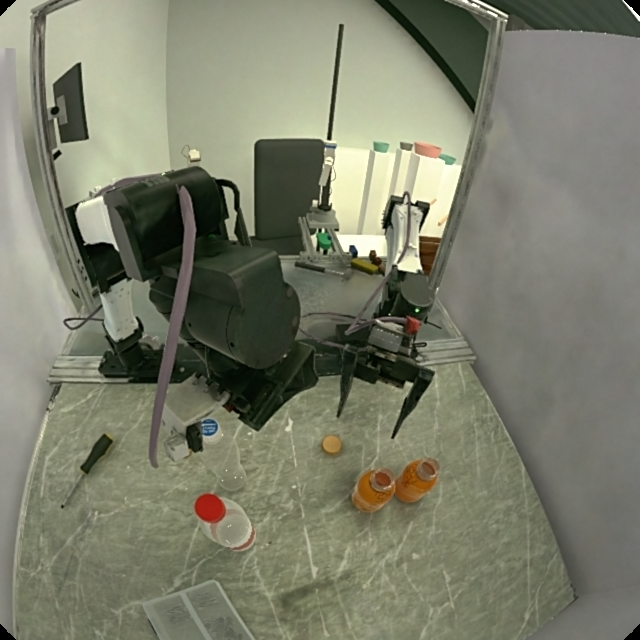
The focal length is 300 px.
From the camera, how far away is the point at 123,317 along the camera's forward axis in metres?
0.47

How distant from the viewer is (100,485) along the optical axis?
0.43 metres

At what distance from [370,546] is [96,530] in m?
0.51

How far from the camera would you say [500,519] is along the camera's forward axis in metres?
0.45

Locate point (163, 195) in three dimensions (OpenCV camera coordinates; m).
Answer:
(-0.102, -0.081, 0.169)

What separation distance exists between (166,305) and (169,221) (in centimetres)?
6.2

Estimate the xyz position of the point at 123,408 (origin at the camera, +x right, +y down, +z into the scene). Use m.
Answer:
(-0.445, 0.200, 0.569)

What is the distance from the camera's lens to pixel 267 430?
23.08 inches

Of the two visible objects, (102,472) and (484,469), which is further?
(484,469)

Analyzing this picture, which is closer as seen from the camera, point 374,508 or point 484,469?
point 374,508

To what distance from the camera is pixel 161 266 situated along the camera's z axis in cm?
18.3

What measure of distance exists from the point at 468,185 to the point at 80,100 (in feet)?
3.36

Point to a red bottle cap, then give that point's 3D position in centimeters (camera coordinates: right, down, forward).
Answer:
[204,509], at (-12.3, 20.2, 26.5)

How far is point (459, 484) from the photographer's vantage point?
1.685 ft

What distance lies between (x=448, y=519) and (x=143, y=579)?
0.56m

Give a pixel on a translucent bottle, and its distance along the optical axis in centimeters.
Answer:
[228,531], 28.8 centimeters

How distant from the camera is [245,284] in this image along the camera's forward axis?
0.16 metres

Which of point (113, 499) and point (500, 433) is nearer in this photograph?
point (113, 499)

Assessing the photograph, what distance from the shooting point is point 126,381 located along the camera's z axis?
2.042 feet
